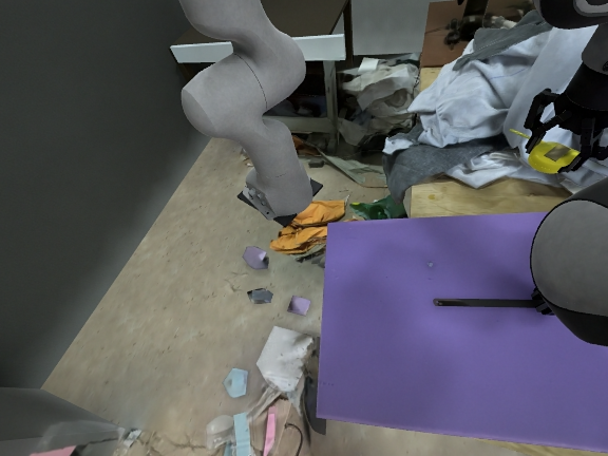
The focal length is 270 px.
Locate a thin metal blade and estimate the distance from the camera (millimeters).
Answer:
(504, 302), 395 millimeters

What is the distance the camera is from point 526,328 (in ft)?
1.223

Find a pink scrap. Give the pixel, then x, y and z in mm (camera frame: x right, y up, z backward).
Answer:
[268,430], at (-138, -819, -1091)

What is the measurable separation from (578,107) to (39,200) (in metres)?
1.845

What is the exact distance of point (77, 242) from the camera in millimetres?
1449

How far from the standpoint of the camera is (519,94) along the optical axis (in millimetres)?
574

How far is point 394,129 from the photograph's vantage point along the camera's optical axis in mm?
1859

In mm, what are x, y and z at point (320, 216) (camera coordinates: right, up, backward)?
(101, 63, -1543)

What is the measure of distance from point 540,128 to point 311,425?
1.173 meters

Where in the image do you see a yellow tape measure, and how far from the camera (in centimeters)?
[561,158], 43.7 centimeters

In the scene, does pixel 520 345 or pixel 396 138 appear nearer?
pixel 520 345

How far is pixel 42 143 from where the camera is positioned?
4.124 ft

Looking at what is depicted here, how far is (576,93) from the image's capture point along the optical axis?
354mm

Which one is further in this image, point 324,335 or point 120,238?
point 120,238

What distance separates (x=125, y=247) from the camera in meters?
1.702

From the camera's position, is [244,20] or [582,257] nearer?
[582,257]

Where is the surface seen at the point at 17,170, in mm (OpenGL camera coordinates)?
(-1219, 245, -1191)

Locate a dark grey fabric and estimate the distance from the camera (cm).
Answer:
[451, 154], 69.0 cm

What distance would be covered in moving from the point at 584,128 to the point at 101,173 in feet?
6.223

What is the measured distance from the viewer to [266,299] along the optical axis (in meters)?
1.409

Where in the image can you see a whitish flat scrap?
(283,363)

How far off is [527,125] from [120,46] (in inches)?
75.70
